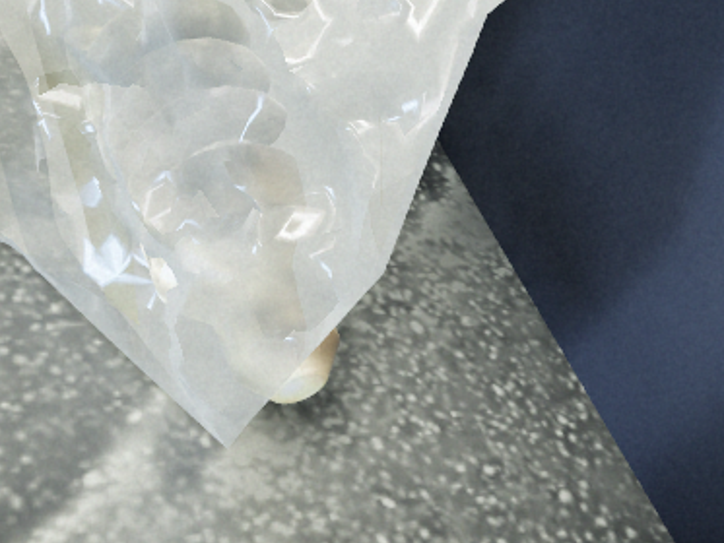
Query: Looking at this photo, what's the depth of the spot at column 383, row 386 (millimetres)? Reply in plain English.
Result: The camera sees the spot at column 383, row 386 at a depth of 248 mm.
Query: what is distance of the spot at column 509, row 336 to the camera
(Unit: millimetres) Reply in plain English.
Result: The camera depth at the spot at column 509, row 336 is 276 mm.
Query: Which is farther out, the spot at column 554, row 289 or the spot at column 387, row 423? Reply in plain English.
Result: When the spot at column 554, row 289 and the spot at column 387, row 423 are compared by camera distance, the farther is the spot at column 554, row 289.
